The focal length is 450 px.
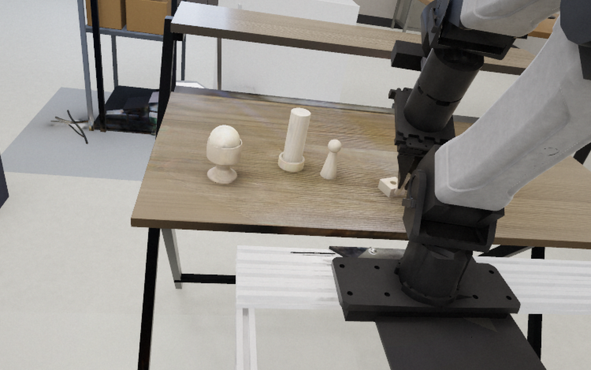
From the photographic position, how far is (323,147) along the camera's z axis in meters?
0.771

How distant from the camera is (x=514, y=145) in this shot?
0.309m

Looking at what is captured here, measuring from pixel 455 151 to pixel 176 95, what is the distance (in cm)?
61.0

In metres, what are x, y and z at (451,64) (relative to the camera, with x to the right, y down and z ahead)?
(0.166, -0.129, 0.481)

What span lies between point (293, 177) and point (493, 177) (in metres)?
0.356

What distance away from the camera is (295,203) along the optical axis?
0.614m

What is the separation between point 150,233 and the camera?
84.6 cm

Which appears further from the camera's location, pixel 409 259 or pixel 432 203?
pixel 409 259

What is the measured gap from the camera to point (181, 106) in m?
0.819

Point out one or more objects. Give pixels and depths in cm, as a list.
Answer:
- wooden ring [282, 162]: 67.9 cm
- thick wooden cylinder [299, 136]: 65.6 cm
- wooden egg cup [222, 158]: 60.1 cm

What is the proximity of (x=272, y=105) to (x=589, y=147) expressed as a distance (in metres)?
1.890

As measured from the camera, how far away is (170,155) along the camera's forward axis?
0.670 metres

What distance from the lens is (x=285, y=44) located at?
0.827 meters

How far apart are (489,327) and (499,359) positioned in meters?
0.040

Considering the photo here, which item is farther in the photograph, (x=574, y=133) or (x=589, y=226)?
(x=589, y=226)

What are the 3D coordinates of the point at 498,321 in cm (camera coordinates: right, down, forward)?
(21.9, 14.7, 48.7)

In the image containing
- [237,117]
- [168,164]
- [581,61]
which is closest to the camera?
[581,61]

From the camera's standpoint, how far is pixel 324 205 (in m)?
0.621
